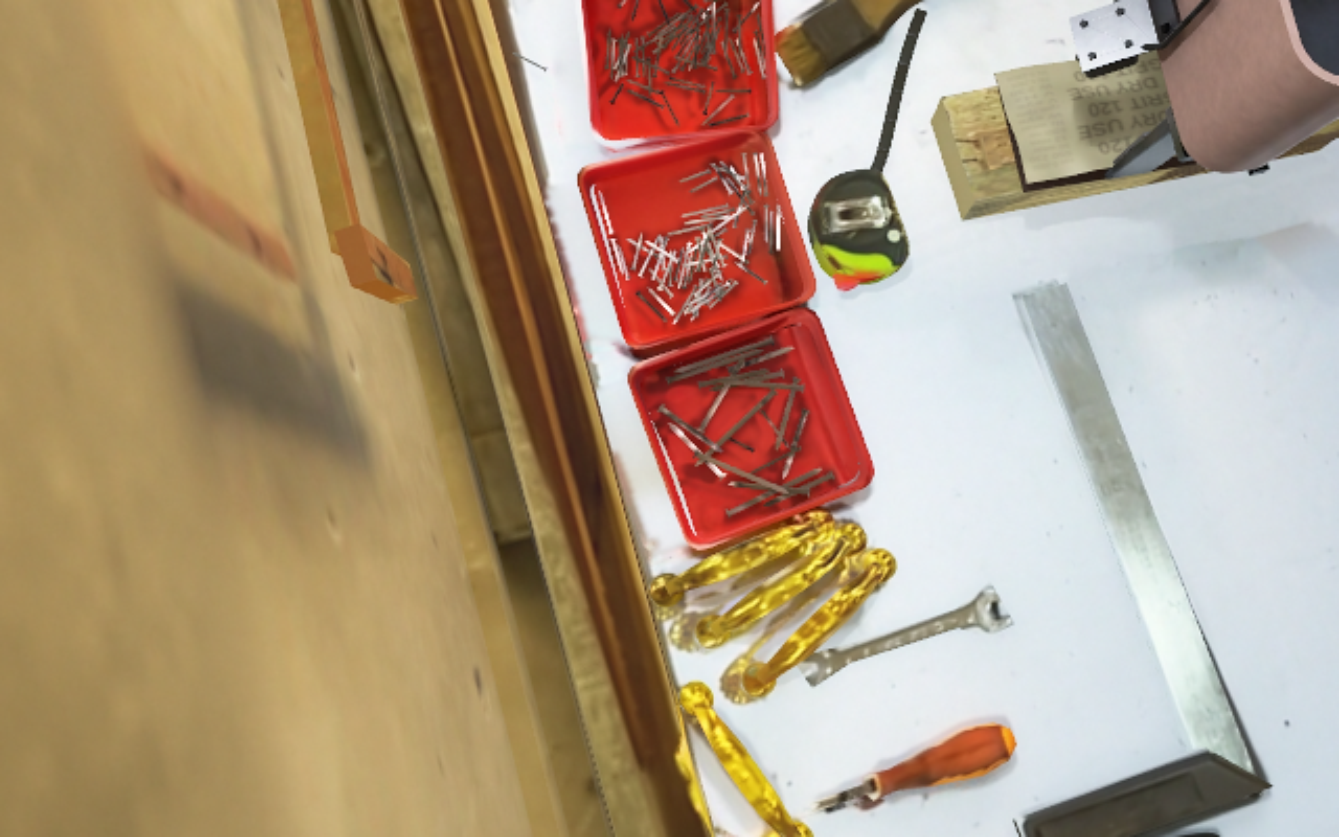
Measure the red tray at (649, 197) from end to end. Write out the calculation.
Physical span ≈ 11.8 cm
Opposite edges: (600, 261), (792, 206)
Span in pixels = sqrt((792 - 600)^2 + (261 - 206)^2) = 200 px
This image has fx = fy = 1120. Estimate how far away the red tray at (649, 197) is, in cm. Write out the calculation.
Distance = focal length * physical span / span in pixels = 1120 * 11.8 / 200 = 66.1 cm
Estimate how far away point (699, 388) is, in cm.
65.4
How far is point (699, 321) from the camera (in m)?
0.66
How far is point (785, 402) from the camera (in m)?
0.65
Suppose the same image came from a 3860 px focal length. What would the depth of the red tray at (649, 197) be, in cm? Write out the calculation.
Distance = focal length * physical span / span in pixels = 3860 * 11.8 / 200 = 227.7 cm
